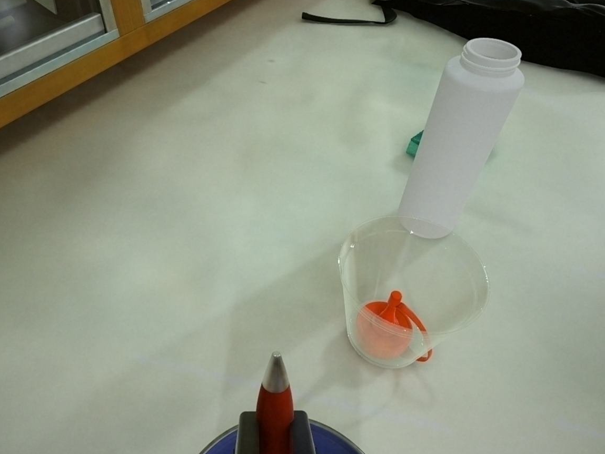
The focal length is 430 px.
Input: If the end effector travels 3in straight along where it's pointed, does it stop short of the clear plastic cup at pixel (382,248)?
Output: Yes.
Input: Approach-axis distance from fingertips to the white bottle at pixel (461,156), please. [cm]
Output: Approximately 17.0cm.
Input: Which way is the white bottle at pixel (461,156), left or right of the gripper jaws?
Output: Confirmed: right.
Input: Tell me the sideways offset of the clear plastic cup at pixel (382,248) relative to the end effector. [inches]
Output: That's 3.2in right.
